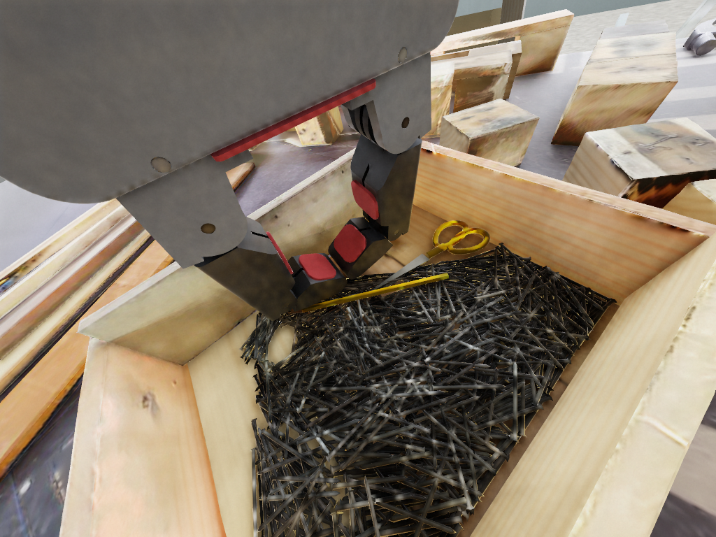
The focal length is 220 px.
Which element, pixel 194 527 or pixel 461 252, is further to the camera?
pixel 461 252

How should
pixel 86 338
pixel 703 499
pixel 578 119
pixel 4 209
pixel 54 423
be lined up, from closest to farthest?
1. pixel 703 499
2. pixel 54 423
3. pixel 86 338
4. pixel 578 119
5. pixel 4 209

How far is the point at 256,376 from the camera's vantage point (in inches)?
7.92

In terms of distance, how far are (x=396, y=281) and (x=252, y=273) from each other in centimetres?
13.9

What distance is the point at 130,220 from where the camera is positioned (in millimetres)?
435

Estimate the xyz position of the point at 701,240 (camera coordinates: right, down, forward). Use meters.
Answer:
(0.192, -0.015, 0.122)

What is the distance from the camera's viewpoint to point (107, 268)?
1.261ft

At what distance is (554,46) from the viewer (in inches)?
19.22

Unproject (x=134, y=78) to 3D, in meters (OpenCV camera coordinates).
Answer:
(-0.062, -0.053, 0.061)

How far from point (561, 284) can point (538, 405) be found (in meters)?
0.107

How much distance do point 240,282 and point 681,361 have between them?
20.3 centimetres

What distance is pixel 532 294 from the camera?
189mm

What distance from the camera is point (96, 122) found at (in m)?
0.062

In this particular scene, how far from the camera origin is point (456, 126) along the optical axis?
31.8 cm

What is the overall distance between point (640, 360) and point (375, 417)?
145 mm

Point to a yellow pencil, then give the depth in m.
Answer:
[419, 281], 0.211 m

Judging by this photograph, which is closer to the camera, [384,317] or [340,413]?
[340,413]

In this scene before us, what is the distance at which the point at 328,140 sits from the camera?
529mm
